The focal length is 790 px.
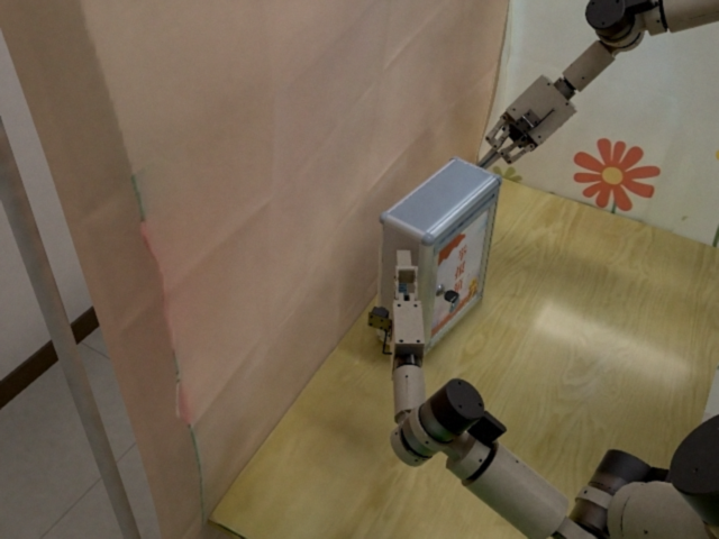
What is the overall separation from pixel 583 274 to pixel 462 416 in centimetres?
73.1

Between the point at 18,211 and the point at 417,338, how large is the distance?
1.782ft

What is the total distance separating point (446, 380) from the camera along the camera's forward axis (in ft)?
4.421

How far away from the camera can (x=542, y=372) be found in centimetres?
136.6

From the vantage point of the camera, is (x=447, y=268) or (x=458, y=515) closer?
(x=458, y=515)

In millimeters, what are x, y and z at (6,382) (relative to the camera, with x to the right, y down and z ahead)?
(-965, 308, 2163)

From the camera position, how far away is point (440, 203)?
123.9cm

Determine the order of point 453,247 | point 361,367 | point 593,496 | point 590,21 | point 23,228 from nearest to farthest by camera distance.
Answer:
point 23,228 < point 593,496 < point 590,21 < point 453,247 < point 361,367

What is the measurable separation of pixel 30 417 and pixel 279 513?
1.280 meters

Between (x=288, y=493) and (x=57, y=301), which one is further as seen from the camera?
(x=288, y=493)

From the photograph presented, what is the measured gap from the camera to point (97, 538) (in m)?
1.919

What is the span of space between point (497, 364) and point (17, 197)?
896 mm

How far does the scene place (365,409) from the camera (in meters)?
1.299

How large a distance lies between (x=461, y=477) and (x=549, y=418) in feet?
1.274

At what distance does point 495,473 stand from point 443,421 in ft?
0.303

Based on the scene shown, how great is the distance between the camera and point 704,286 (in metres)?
1.530

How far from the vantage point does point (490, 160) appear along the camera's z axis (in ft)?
4.381

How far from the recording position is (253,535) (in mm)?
1134

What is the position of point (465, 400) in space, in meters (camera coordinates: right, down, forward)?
(0.124, 0.153, 0.927)

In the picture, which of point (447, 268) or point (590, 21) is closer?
point (590, 21)

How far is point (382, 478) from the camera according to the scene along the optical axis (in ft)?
3.955

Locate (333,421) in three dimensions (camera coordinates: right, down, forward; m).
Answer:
(-0.043, 0.246, 1.279)

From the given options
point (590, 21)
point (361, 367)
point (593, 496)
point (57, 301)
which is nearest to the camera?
point (57, 301)
